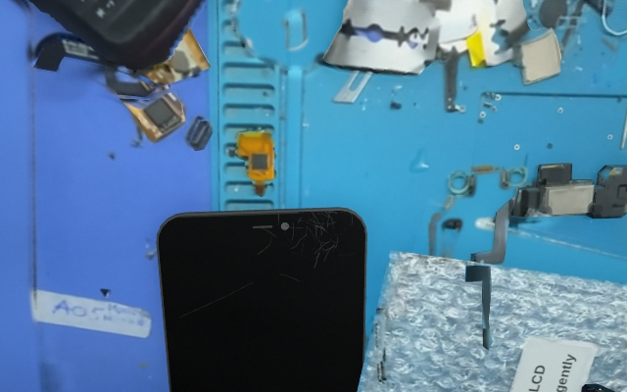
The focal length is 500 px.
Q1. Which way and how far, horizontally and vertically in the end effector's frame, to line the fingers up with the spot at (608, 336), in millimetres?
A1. Right: 113 millimetres / down: 47 millimetres.

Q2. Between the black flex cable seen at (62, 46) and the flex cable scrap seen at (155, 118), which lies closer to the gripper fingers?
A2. The flex cable scrap.

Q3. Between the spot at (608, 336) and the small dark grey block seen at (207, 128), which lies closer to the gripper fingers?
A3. The small dark grey block seen at (207, 128).

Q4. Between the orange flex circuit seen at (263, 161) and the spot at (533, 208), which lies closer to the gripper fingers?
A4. The orange flex circuit seen at (263, 161).

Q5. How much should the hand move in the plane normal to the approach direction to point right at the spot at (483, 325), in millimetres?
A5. Right: 60 millimetres / down: 35 millimetres.

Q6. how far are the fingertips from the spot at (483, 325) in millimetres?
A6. About 107 millimetres.

